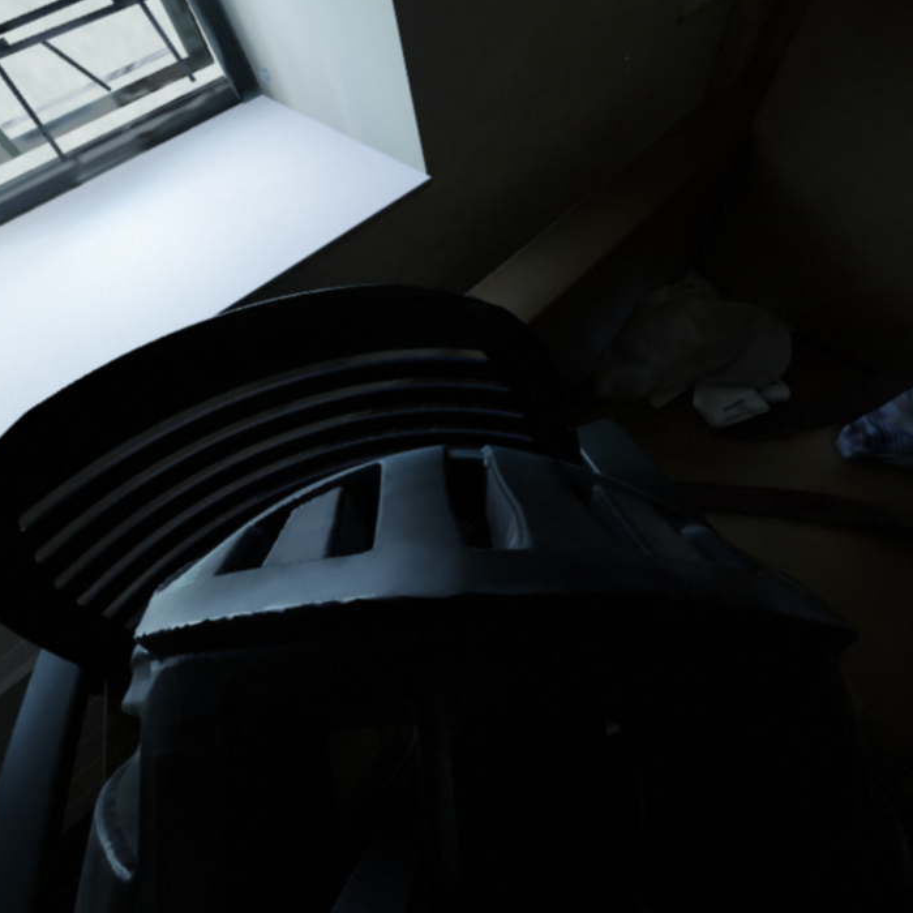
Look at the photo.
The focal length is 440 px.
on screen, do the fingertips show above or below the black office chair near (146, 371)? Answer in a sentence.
The fingertips appear below the black office chair near (146, 371) in the image.
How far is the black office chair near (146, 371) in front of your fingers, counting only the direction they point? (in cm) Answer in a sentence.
That'd be 22.2 centimetres.
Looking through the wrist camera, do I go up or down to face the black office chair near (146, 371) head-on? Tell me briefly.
Up.
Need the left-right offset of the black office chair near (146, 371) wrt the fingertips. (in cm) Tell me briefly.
Roughly 21.7 centimetres left.
